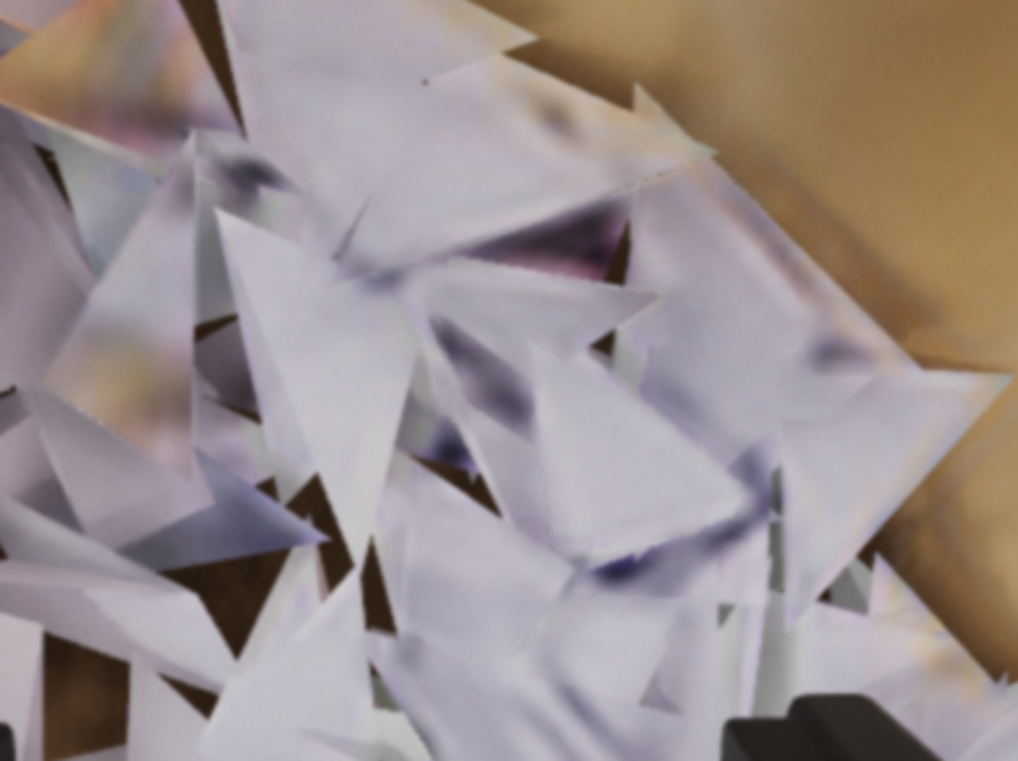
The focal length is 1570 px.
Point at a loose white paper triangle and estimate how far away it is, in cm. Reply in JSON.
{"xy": [858, 462], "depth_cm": 12.5}
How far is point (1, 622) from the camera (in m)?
0.116
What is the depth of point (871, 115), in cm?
12.2
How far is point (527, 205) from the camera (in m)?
0.116
